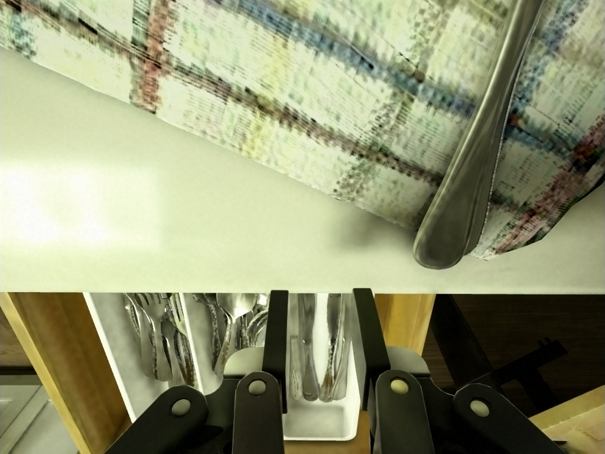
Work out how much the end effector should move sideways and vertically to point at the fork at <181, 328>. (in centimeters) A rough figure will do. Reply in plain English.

15 centimetres left and 19 centimetres down in the tool frame.

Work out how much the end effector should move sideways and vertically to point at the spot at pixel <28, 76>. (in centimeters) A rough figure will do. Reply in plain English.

11 centimetres left and 8 centimetres up in the tool frame.

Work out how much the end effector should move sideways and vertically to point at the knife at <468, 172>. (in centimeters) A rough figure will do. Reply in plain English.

6 centimetres right and 5 centimetres up in the tool frame.

